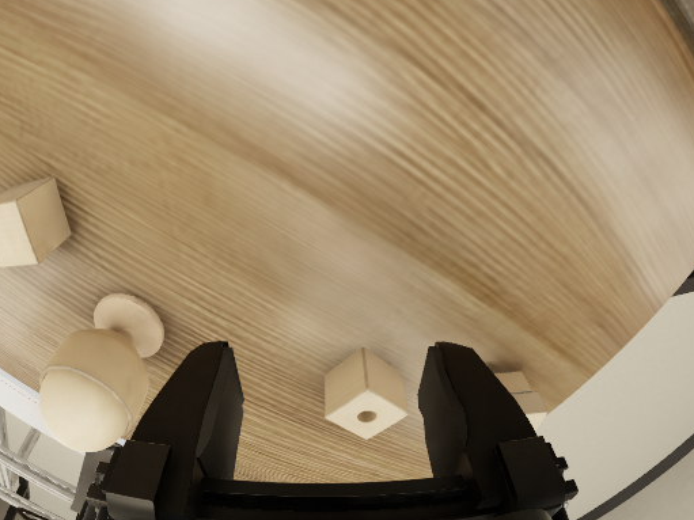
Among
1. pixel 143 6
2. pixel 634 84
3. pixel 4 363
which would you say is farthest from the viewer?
pixel 4 363

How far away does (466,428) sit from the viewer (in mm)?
71

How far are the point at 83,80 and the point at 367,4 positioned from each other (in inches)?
4.55

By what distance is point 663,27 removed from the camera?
0.117 m

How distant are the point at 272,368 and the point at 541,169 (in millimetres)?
165

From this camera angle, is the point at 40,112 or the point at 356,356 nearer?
the point at 40,112

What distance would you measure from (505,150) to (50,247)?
20.0 cm

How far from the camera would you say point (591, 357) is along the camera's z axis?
213mm

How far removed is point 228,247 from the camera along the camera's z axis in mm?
162

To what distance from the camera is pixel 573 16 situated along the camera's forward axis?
0.389ft

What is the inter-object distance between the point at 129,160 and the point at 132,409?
10.4 cm

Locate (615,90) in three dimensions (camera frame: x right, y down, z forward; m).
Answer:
(0.122, -0.077, 0.133)

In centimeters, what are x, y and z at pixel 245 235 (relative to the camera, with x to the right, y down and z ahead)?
(-4.3, -1.1, 16.0)

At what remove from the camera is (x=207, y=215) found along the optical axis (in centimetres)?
15.4

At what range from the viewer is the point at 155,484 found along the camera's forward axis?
5.3cm

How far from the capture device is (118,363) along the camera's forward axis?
13.4 cm

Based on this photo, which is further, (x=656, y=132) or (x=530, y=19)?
(x=656, y=132)

